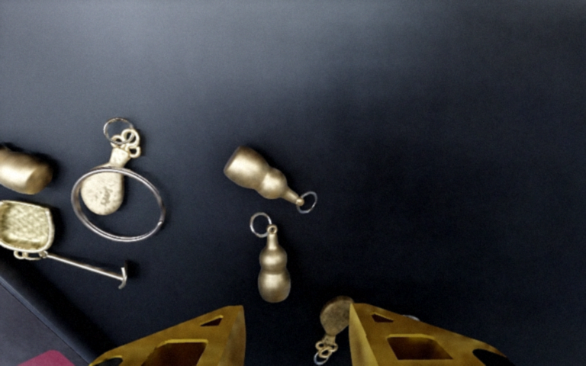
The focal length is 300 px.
From this vantage point, how far off is the brass charm at (332, 309)? Tell me briefly.
=> 114 millimeters from the camera.
Distance between end-effector fingertips and the brass gourd charm at (238, 166)? Tell me briefly.
=> 48 millimeters away.
Please find the distance between the point at (429, 294) and the gripper's fingertips. Tell me briefly.
=> Around 59 millimeters, I'd say.
Vertical offset of the point at (98, 354) w.r.t. gripper axis, gripper frame. Tell me briefly.
=> Around 32 millimeters down, I think.
What direction, left or right, puts the gripper in line with the brass charm at (332, 309)? Tell me briefly.
=> Right, no doubt.
